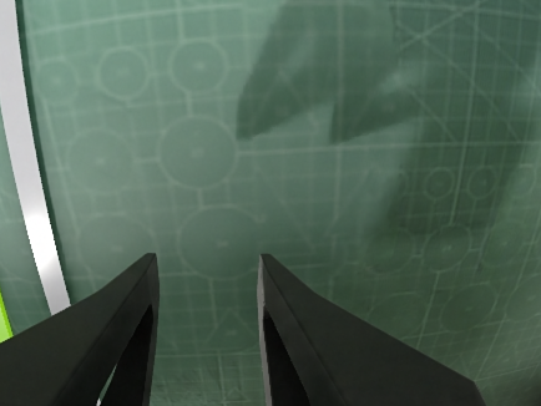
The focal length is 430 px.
Query: 15 inches — is the white offcut strip seen at [55, 298] closer than that to the camera?
(a) Yes
(b) No
Result: (a) Yes
Query: What is the distance between the camera and pixel [470, 35]?
(a) 5.3 inches
(b) 9.4 inches
Result: (a) 5.3 inches
Query: Quick one: depth of pixel [91, 157]?
(a) 5.6 inches
(b) 2.6 inches
Result: (a) 5.6 inches
Query: Pixel [262, 153] to the white offcut strip seen at [55, 298], how far?
(a) 7.4 inches
(b) 4.3 inches
(c) 2.5 inches
Result: (b) 4.3 inches
